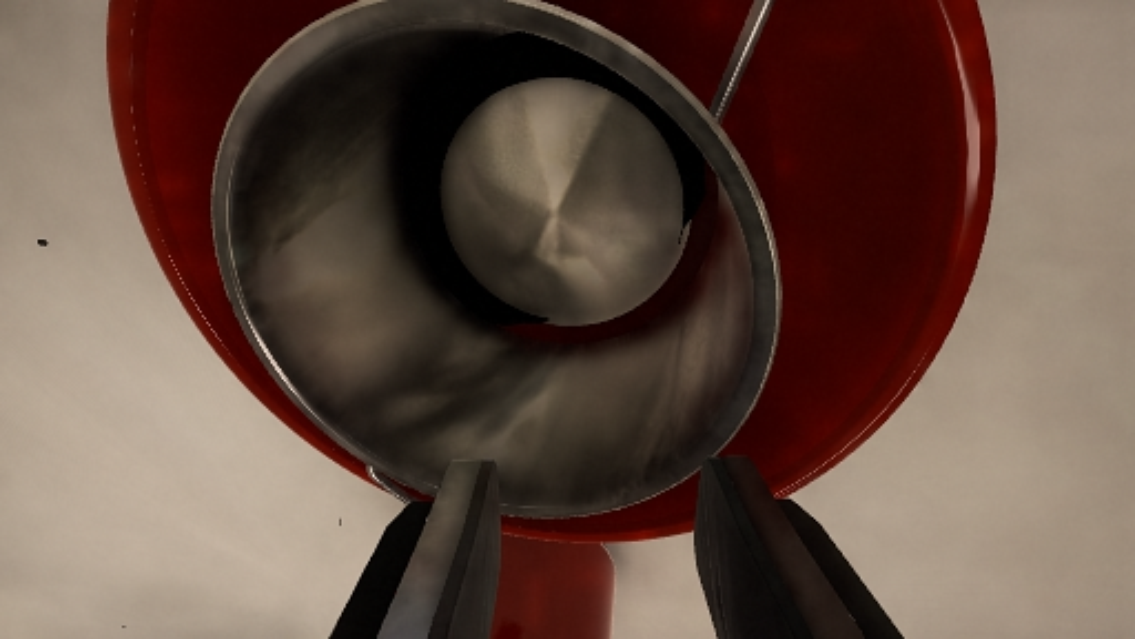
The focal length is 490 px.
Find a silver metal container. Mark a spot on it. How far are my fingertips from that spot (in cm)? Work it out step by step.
Where the fingertips would meet: pixel (598, 497), depth ≈ 8.1 cm
Silver metal container: pixel (659, 382), depth ≈ 11.8 cm
Forward = object depth - fingertip depth = 11.8 - 8.1 = 3.7 cm
Right of the fingertips ≈ 1.7 cm
Down from the fingertips ≈ -1.4 cm
Total distance = √(forward² + right² + down²) = √(3.7² + 1.7² + (-1.4)²) = 4.3 cm
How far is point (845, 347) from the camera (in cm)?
10.3
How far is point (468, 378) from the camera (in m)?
0.136
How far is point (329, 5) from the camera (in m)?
0.102
